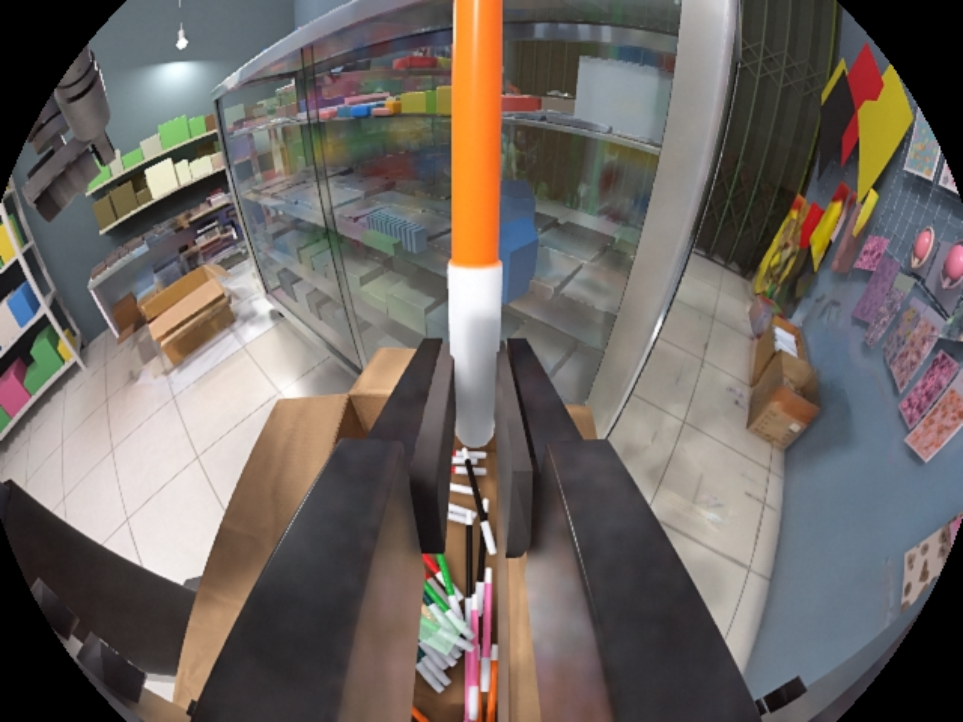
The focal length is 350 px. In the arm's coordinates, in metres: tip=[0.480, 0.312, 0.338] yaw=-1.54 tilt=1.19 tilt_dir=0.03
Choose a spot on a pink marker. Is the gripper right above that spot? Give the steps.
Pink marker: pixel (471, 700)
Spot straight below the gripper: (472, 591)
Offset right in the picture ≈ -0.001 m
Offset up in the picture ≈ -0.125 m
Picture right, in the arm's axes = (cos(yaw), sin(yaw)) = (cos(-1.54), sin(-1.54)) = (0.031, -1.000)
Picture up, in the arm's axes = (-sin(yaw), cos(yaw)) = (1.000, 0.031)
Move = offset right · picture right + offset up · picture up = -0.001 · (0.031, -1.000) + (-0.125) · (1.000, 0.031) = (-0.125, -0.003) m
Target = tip + move = (0.480, 0.312) + (-0.125, -0.003) = (0.355, 0.309) m
Distance to move = √((-0.125)² + (-0.003)²) = 0.125 m
Lined up (within 0.02 m)? 0.125 ≥ 0.02, so no
